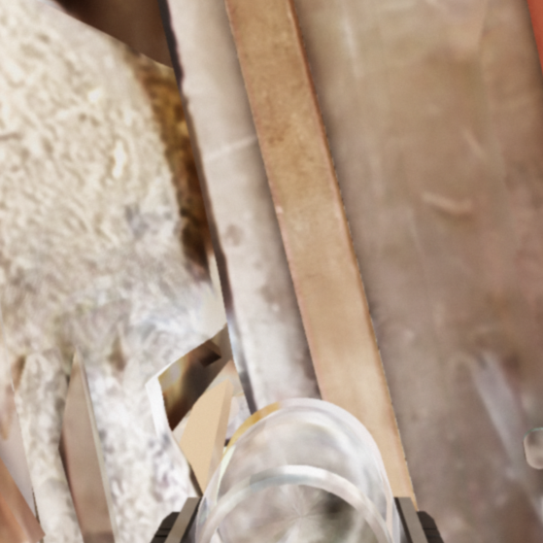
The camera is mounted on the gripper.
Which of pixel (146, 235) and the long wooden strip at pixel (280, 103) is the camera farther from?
Pixel (146, 235)
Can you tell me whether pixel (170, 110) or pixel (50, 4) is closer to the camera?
Pixel (170, 110)
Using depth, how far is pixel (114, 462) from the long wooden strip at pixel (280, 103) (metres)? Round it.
0.28 m
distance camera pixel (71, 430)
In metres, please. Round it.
0.34 m
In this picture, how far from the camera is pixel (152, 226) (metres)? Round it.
0.34 m
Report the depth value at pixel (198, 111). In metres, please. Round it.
0.31 m
